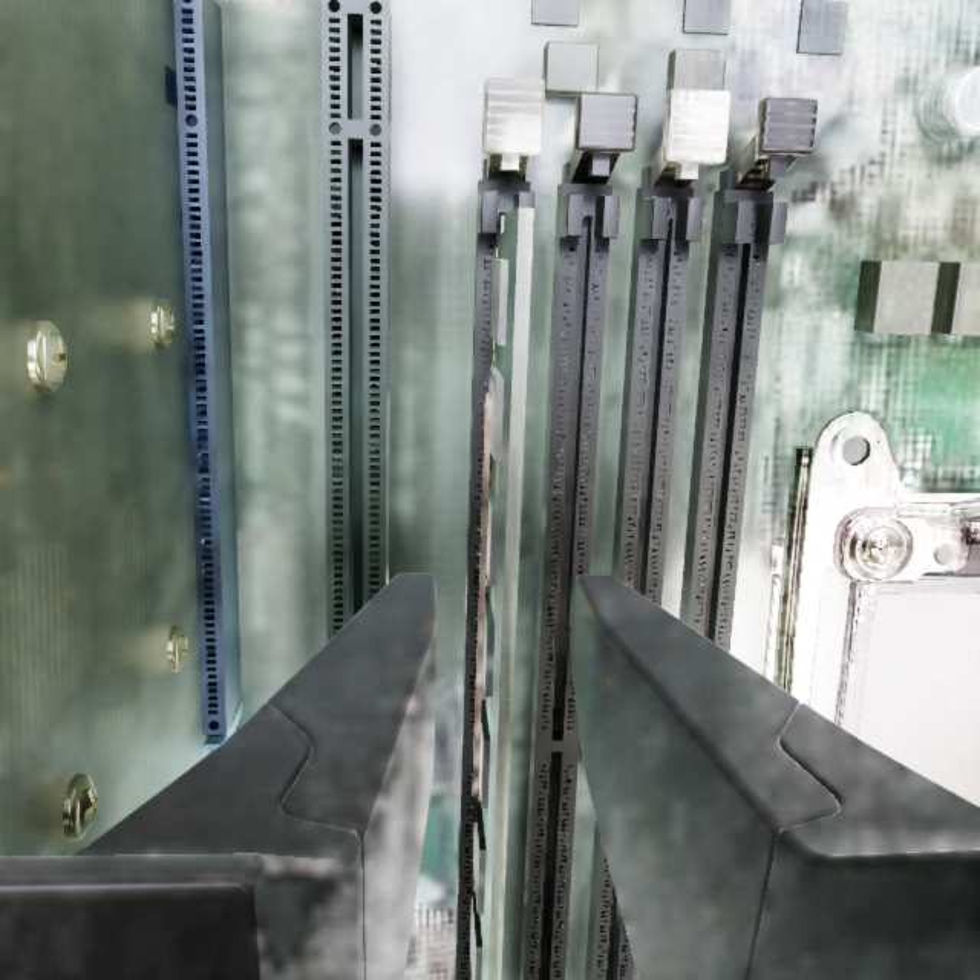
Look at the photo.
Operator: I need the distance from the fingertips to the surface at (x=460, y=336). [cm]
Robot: 4.0 cm
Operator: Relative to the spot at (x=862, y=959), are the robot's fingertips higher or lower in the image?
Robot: Higher
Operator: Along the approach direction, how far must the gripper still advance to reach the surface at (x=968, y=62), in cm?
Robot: 3.9 cm
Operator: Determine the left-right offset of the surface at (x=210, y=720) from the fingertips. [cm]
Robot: 3.7 cm to the left
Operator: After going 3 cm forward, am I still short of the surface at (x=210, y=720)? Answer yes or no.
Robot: No
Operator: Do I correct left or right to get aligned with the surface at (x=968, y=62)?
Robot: Right
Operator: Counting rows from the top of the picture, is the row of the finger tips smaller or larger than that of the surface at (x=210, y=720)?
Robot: Smaller
